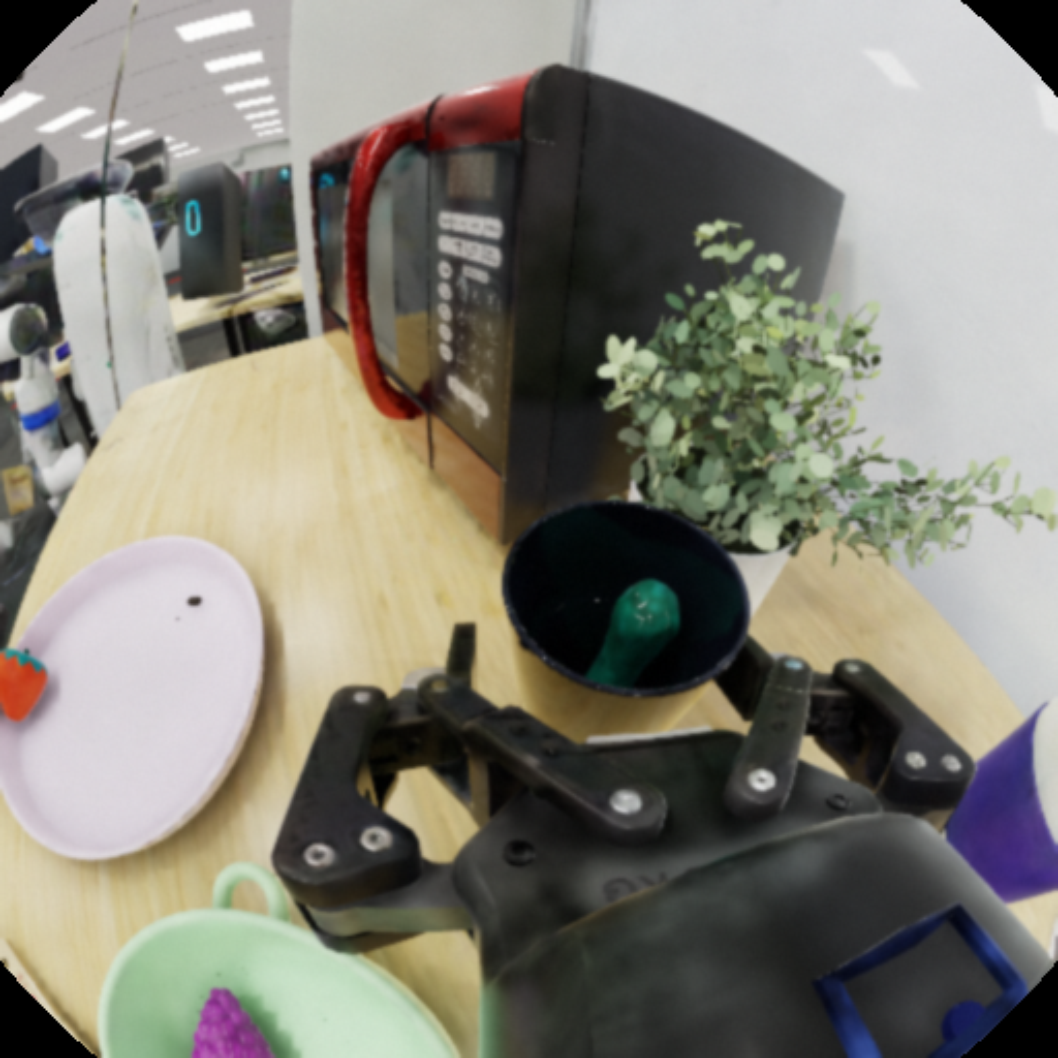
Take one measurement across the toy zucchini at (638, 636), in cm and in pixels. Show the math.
True span ≈ 2.2 cm
Opposite edges: (609, 624), (663, 647)
Span in pixels = sqrt((663 - 609)^2 + (647 - 624)^2) = 59 px
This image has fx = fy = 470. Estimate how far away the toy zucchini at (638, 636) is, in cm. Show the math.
Depth = focal length * true span / span in pixels = 470 * 2.2 / 59 = 17.5 cm
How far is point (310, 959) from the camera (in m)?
0.128
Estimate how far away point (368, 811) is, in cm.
6.7
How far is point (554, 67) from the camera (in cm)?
12.5
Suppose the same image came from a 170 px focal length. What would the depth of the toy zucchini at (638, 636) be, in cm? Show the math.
Depth = focal length * true span / span in pixels = 170 * 2.2 / 59 = 6.3 cm
